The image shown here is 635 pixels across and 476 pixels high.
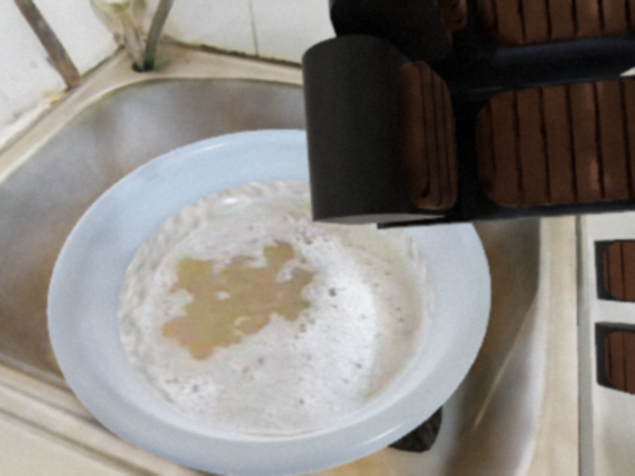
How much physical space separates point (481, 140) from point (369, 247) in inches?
17.15

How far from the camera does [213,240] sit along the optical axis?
496 mm

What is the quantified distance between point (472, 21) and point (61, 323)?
0.350 metres

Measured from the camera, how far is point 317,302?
43.5cm

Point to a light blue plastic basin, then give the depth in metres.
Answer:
(385, 325), 0.419 metres

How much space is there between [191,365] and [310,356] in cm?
11.2

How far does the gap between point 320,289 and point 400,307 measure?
0.089 m

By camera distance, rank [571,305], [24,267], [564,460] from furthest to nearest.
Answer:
[24,267] → [571,305] → [564,460]

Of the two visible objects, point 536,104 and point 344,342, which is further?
point 344,342

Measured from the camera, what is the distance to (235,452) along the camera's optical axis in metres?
0.254

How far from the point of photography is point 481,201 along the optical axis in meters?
0.063

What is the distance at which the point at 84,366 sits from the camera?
292 mm

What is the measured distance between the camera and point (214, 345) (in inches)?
15.65

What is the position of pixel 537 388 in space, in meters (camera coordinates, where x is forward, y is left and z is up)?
(0.283, -0.154, -0.106)

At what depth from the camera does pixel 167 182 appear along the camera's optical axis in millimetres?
472

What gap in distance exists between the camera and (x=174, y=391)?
0.365 metres

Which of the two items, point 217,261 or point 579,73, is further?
point 217,261

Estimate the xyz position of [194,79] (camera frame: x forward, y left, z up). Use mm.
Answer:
(523, 159, 204)
